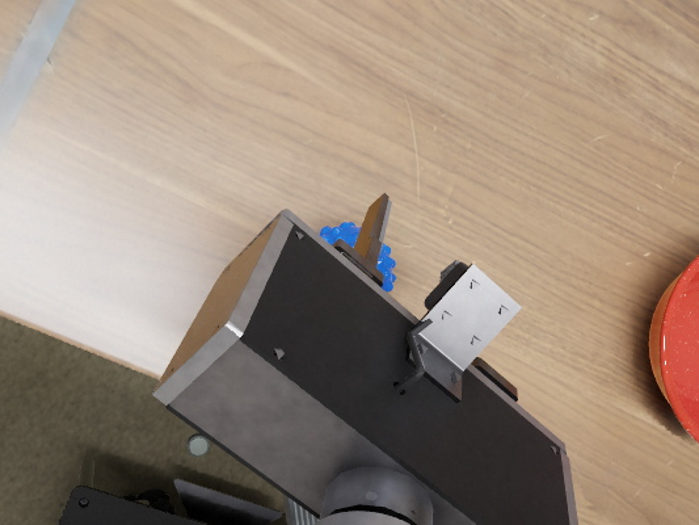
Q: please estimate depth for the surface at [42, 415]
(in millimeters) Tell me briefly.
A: Approximately 1236mm.
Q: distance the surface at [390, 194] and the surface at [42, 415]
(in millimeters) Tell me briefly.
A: Approximately 972mm.
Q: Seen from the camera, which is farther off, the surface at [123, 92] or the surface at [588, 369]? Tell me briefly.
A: My answer is the surface at [588, 369].
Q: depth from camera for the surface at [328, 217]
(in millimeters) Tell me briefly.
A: Close to 483mm.
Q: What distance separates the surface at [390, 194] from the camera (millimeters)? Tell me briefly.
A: Around 496mm.
